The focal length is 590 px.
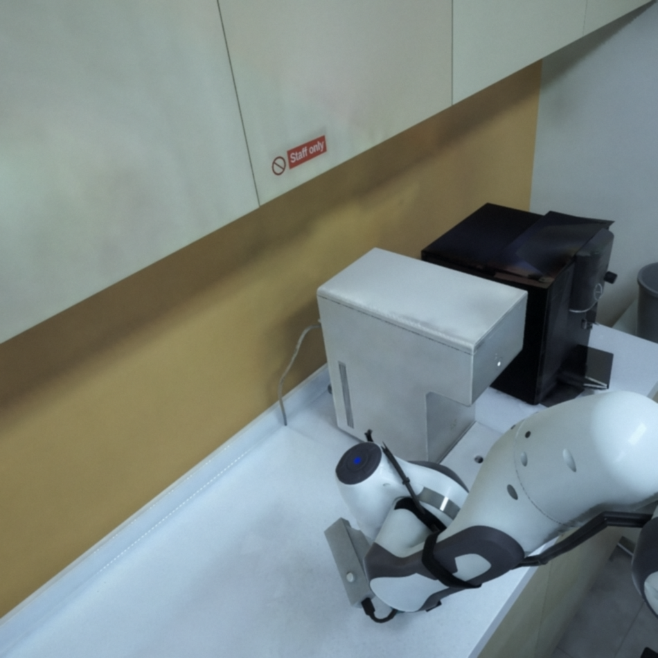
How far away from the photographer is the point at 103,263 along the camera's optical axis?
58.9 cm

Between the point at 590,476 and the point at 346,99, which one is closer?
the point at 590,476

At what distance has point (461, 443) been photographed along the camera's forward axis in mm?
1230

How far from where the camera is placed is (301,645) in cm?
96.3

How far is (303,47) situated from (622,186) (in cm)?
140.1

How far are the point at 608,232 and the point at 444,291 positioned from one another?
17.06 inches

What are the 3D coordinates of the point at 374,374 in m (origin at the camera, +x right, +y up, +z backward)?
(0.087, -0.087, -1.122)

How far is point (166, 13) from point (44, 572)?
94.4 cm

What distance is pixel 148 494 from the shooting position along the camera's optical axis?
1.166 metres

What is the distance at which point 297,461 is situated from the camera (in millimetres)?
1277

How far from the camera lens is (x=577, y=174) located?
6.008ft

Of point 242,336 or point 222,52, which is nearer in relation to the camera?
point 222,52

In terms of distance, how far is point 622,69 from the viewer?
1596 mm

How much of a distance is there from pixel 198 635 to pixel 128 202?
75.9 cm

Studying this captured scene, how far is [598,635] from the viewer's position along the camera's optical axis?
1.729 meters

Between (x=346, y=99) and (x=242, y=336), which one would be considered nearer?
(x=346, y=99)

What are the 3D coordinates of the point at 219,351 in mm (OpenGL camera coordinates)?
(-217, -44, -1175)
